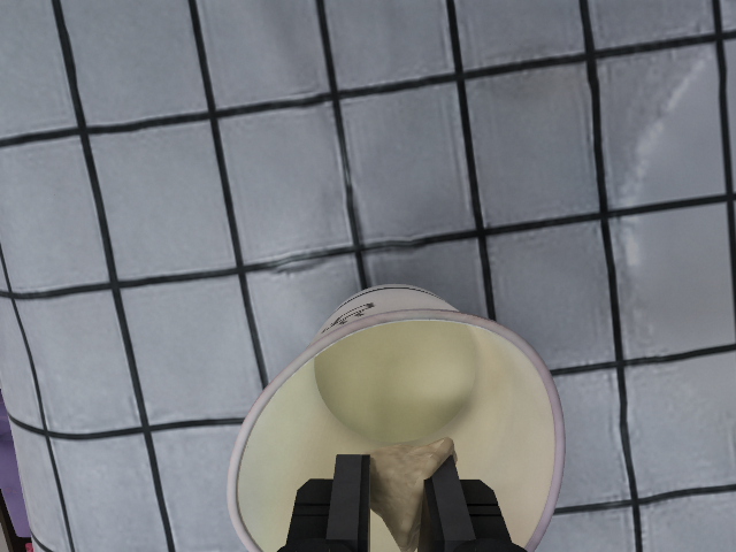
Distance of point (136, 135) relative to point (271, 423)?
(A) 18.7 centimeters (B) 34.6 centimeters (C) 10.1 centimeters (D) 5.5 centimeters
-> C
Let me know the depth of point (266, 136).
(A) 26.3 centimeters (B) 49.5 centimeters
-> A
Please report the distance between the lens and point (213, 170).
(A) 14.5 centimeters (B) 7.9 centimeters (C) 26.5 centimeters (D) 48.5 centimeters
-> C
